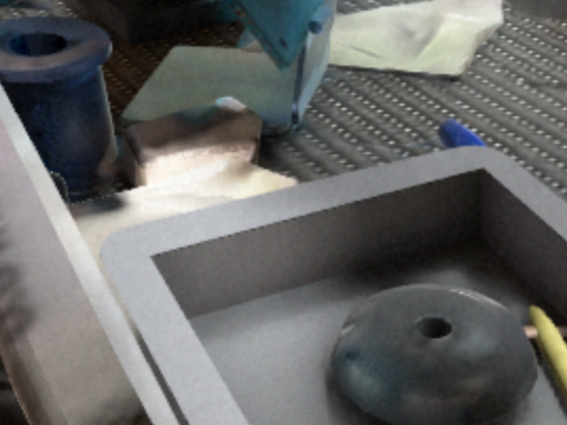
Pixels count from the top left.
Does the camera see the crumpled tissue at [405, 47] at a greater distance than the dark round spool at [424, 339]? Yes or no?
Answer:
yes
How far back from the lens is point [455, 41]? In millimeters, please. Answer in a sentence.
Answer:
Relative to the camera, point [455, 41] sits at a depth of 429 millimeters.
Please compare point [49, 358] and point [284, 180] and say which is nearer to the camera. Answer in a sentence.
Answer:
Between point [49, 358] and point [284, 180], the one closer to the camera is point [49, 358].
